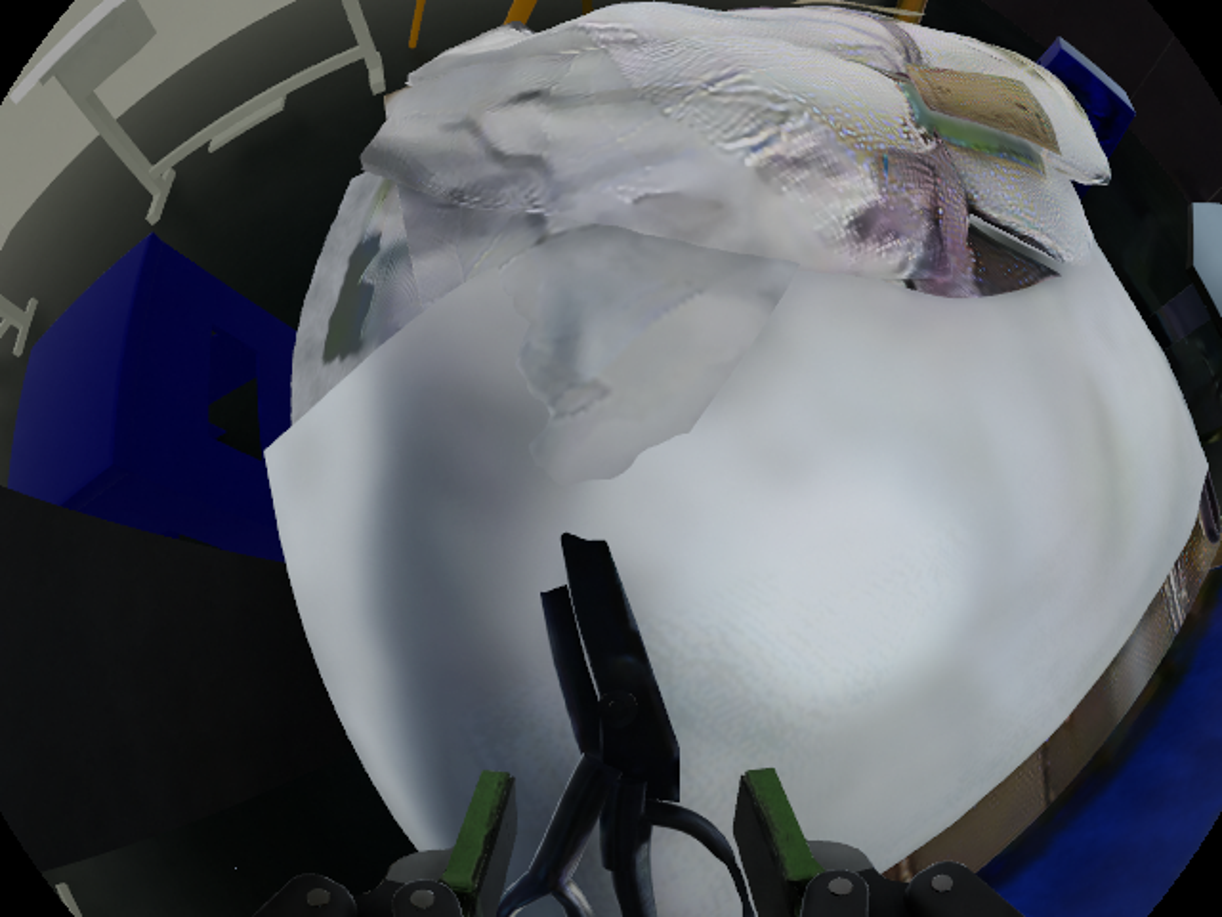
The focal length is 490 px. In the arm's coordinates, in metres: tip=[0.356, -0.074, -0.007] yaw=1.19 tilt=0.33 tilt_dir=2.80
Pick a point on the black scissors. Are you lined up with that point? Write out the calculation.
Black scissors: at (640, 761)
Going straight down, the gripper lands at: (625, 769)
Gap right in the picture ≈ 0.005 m
Gap up in the picture ≈ 0.003 m
Picture right, in the arm's axes = (cos(yaw), sin(yaw)) = (cos(1.19), sin(1.19)) = (0.372, 0.928)
Picture up, in the arm's axes = (-sin(yaw), cos(yaw)) = (-0.928, 0.372)
Move = gap right × picture right + gap up × picture up = 0.005 × (0.372, 0.928) + 0.003 × (-0.928, 0.372) = (-0.001, 0.006) m
New position = tip + move = (0.356, -0.074) + (-0.001, 0.006) = (0.355, -0.068) m
Distance to move = √((-0.001)² + 0.006²) = 0.006 m
Lined up (within 0.02 m)? 0.006 < 0.02, so yes
